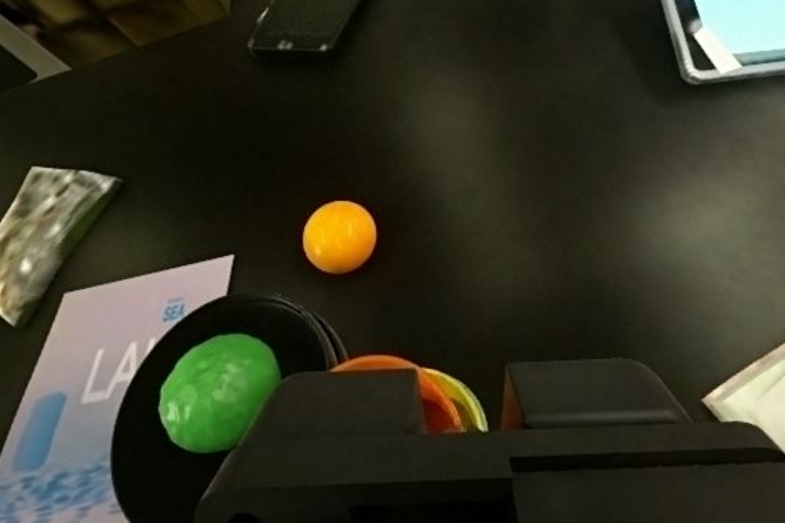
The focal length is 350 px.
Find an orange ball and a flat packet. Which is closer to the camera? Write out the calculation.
Orange ball: pixel (325, 233), depth: about 35.2 cm
Flat packet: pixel (28, 270), depth: about 44.4 cm
Comparison: 35.2 < 44.4
Answer: orange ball
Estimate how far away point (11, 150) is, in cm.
62.0
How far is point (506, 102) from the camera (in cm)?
47.6
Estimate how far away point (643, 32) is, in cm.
49.4
